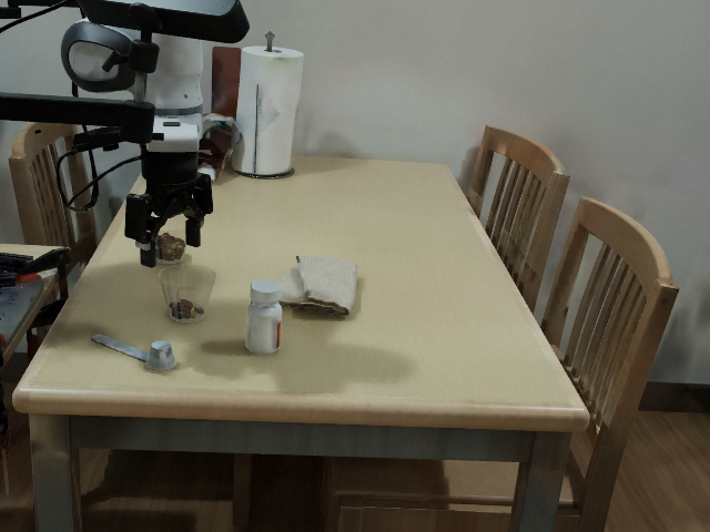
Quick one: is the clear cup at (181, 296) under 0.1 feet wide? Answer: no
The white paper towel roll is how far from the camera? Answer: That's 6.7 feet.
How about the white pill bottle, does it exceed 0.35 feet across? Answer: no
What's the distance to the towel at (311, 287) from the camera position? Answer: 4.8 feet from the camera.
